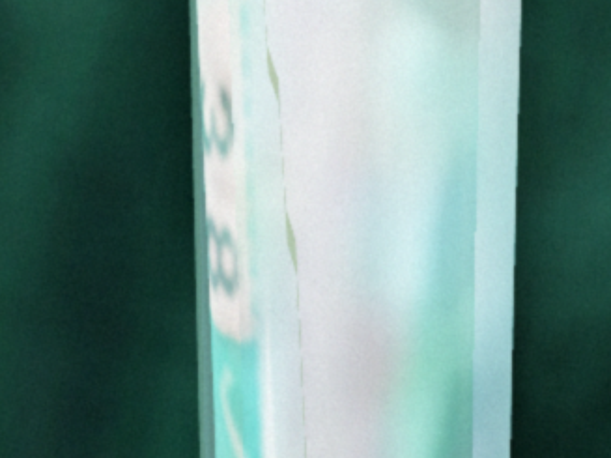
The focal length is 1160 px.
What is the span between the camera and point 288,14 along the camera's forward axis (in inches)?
3.21

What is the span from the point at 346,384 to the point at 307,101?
0.021 m

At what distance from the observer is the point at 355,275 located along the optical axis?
8.4 cm

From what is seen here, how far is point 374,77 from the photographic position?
8.1 cm

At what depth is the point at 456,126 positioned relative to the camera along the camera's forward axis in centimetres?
8.4

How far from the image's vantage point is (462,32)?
83 mm

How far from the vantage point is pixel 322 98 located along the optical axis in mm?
82

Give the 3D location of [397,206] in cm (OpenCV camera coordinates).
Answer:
(0.7, -0.2, 8.3)

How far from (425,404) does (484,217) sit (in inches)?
0.59

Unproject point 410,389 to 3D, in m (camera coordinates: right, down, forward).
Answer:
(0.008, 0.012, 0.086)

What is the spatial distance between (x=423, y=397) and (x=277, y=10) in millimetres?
31

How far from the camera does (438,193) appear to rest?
84 mm

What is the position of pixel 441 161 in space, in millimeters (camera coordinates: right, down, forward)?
(10, -5, 84)

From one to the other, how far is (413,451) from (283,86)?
0.029 m

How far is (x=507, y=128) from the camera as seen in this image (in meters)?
0.089

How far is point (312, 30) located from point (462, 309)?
0.024 m

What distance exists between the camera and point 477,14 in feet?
0.274
